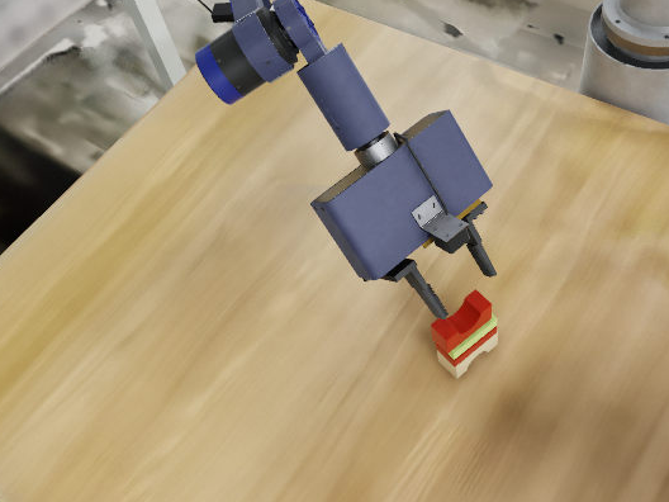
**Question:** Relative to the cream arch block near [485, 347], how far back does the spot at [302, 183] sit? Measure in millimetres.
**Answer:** Around 190 mm, I think.

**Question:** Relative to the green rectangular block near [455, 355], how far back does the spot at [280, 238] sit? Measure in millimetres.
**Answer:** Around 185 mm, I think.

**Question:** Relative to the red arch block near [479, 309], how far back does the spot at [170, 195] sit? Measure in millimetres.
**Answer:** Around 272 mm, I think.

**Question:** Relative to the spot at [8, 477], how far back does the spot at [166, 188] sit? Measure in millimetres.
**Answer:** Around 199 mm, I think.

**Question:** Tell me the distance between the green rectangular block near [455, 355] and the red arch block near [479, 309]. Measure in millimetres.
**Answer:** I'd say 54 mm.

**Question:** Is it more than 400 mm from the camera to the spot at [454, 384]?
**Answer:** Yes.

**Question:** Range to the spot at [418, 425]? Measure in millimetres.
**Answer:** Its depth is about 768 mm.

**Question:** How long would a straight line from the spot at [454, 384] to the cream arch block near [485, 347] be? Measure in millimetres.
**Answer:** Straight line: 51 mm.

